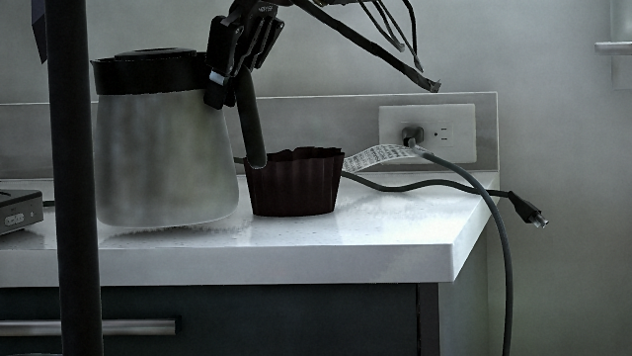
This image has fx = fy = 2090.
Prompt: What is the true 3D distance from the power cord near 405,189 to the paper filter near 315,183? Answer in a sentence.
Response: It comes to 22 centimeters.

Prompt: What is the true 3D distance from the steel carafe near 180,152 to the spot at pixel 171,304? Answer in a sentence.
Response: It comes to 16 centimeters.

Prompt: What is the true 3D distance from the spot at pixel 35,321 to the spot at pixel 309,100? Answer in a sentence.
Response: It comes to 69 centimeters.

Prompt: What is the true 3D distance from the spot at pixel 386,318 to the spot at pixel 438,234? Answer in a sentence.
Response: It comes to 10 centimeters.

